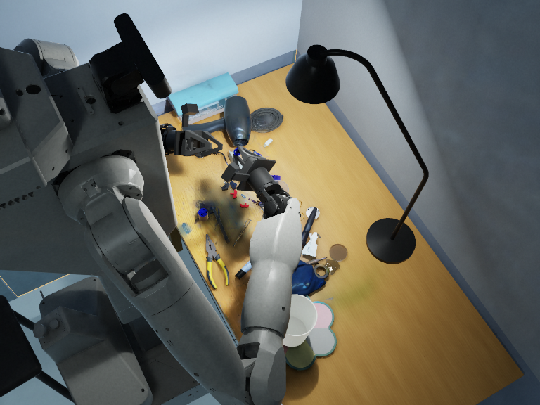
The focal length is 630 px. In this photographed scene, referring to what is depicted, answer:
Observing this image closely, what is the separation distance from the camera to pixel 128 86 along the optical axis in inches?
43.45

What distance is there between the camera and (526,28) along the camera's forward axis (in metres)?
1.156

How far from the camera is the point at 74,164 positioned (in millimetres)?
1113

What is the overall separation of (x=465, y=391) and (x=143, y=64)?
113.9 centimetres

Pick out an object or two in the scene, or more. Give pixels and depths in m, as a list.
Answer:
- black soldering iron (311, 218): 1.805 m
- light blue case (222, 82): 2.003 m

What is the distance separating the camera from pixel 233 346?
47.98 inches

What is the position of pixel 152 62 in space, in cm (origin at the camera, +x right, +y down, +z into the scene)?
(-20.0, -23.8, 107.8)

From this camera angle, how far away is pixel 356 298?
171.8cm

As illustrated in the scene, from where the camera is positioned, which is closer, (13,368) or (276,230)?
(276,230)

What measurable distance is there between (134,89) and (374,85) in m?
0.827

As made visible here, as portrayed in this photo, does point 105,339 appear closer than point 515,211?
No

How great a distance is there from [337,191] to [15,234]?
0.971m

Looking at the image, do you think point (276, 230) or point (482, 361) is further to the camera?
point (482, 361)

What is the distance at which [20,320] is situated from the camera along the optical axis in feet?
7.208

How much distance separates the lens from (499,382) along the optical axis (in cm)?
162.3

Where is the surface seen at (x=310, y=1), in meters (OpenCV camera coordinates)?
(0.120, -0.598, 1.888)

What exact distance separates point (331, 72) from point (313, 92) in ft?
0.170

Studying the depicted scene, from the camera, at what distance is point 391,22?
5.064 ft
